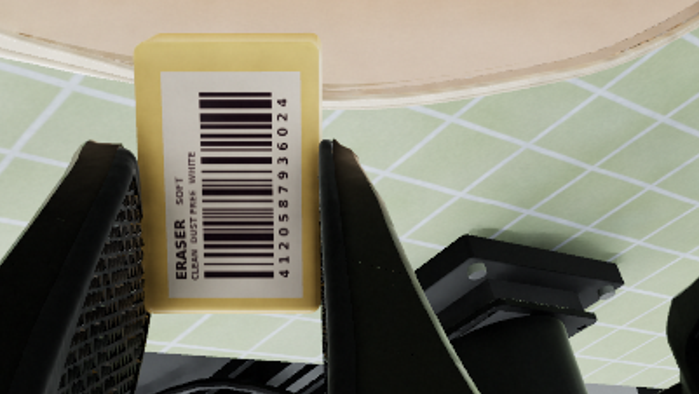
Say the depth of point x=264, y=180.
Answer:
about 12.2 cm
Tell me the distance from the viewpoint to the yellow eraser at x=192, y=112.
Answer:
about 12.0 cm
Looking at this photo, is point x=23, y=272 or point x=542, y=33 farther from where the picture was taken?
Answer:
point x=542, y=33
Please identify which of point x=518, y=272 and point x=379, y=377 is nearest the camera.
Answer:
point x=379, y=377
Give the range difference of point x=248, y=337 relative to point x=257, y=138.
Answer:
about 41.5 cm
